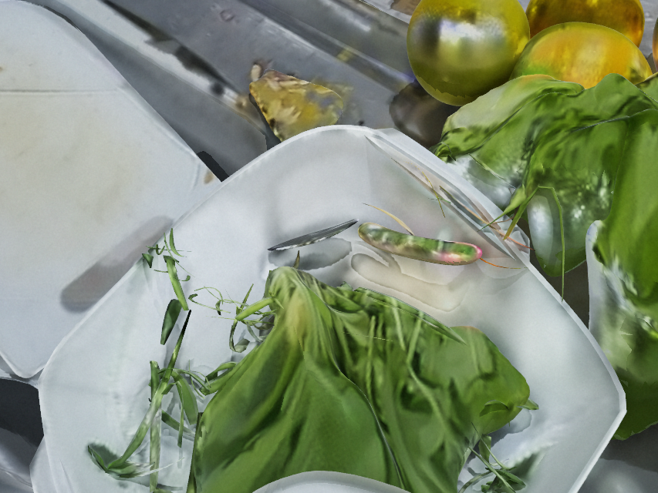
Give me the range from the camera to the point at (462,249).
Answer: 35.7 cm.
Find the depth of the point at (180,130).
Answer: 58.3 cm.
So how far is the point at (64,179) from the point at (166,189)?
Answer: 8.2 cm.
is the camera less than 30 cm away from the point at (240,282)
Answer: No.
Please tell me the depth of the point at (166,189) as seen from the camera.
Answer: 49.2 cm.
